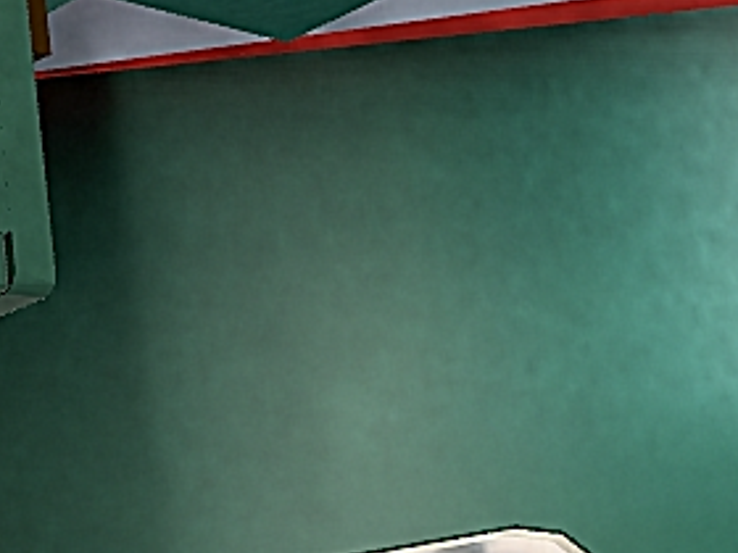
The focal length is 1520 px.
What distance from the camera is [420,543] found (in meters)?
0.337

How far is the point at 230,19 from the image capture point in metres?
0.262

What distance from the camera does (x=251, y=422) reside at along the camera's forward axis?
34.4cm

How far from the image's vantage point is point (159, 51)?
291mm

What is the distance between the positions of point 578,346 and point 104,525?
11.1 centimetres

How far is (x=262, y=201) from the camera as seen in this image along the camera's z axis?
1.173 feet

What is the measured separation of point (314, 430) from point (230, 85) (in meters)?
0.085

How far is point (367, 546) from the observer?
337 millimetres

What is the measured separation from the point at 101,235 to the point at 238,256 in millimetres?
31

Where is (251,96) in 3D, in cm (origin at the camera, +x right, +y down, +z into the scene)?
(-2.8, -4.3, 36.4)

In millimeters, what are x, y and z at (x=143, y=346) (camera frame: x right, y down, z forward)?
(-50, 15, 348)

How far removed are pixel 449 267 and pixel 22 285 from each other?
19.3cm

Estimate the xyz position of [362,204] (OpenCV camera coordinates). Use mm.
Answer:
(-1, -17, 357)

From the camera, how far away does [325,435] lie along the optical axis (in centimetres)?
34.3

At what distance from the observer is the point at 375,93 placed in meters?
0.365

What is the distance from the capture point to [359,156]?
36.0 cm
